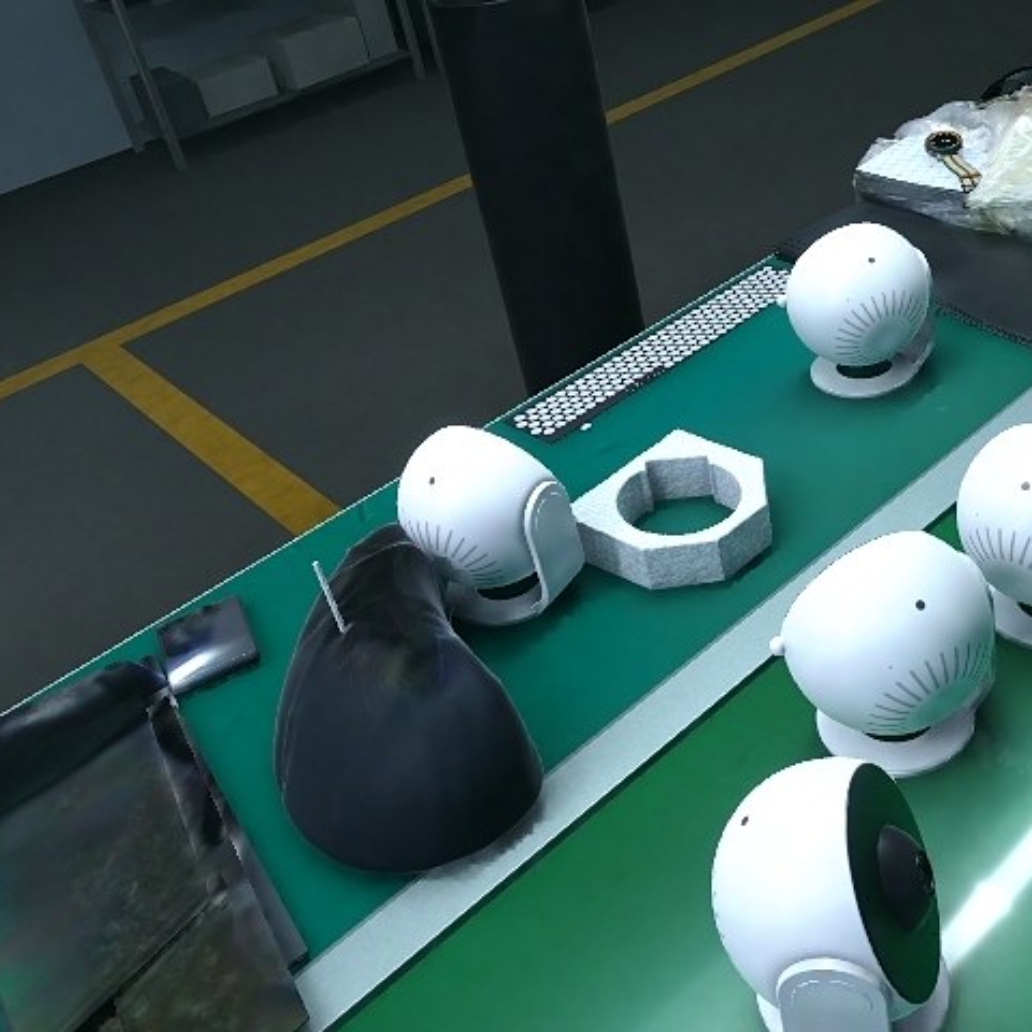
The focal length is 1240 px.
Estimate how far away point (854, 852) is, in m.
0.488
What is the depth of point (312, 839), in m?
0.675
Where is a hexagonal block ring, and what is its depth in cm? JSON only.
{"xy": [691, 459], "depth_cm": 88.4}
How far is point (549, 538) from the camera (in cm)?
79.1
